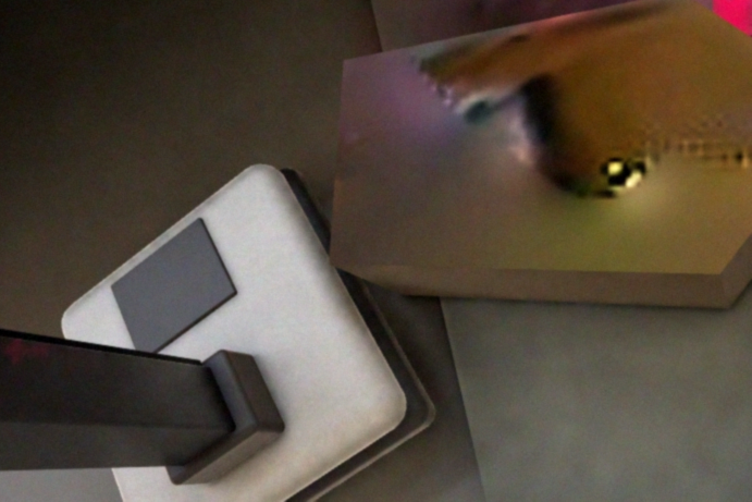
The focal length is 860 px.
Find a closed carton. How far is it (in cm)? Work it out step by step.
Pixel: (426, 192)
Edge pixels: (538, 300), (550, 18)
Span in the image = sqrt((550 - 538)^2 + (300 - 18)^2) = 282 px
True span ≈ 39.7 cm
Depth = focal length * true span / span in the image = 860 * 39.7 / 282 = 121.1 cm
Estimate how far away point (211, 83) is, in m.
1.71
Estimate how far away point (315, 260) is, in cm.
128.4
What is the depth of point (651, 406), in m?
1.20
